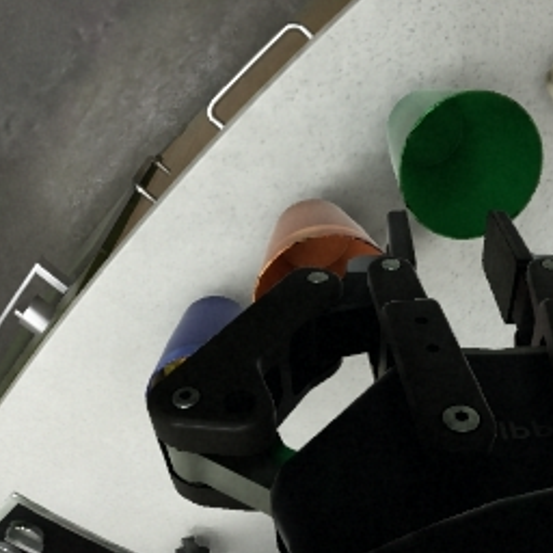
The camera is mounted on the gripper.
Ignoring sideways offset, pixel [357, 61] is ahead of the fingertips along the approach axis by 15.8 cm.
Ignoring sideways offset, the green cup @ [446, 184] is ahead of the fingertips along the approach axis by 13.8 cm.
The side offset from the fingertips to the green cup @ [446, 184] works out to 2.4 cm right.
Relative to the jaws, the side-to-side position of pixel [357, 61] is 3.1 cm left.
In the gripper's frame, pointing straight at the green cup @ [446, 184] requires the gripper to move down.
